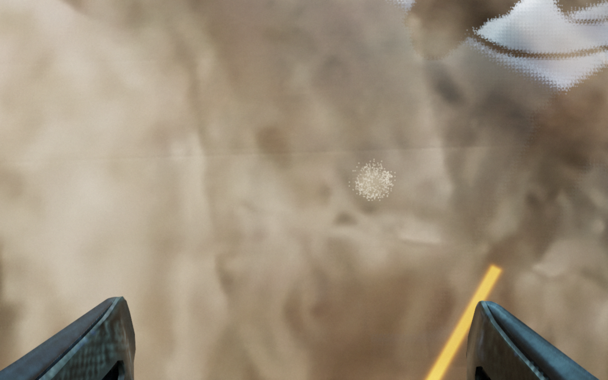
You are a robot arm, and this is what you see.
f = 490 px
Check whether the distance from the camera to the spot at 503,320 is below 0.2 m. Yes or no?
Yes.

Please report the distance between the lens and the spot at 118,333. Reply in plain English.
Its depth is about 0.09 m.

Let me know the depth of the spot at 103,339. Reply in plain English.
Looks like 0.08 m.

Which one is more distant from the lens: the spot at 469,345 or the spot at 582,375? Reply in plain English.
I'd go with the spot at 469,345.

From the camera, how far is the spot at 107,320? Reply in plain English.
Looks like 0.09 m.

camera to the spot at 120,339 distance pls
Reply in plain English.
Somewhere near 0.09 m.

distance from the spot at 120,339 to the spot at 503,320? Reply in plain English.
My estimate is 0.07 m.

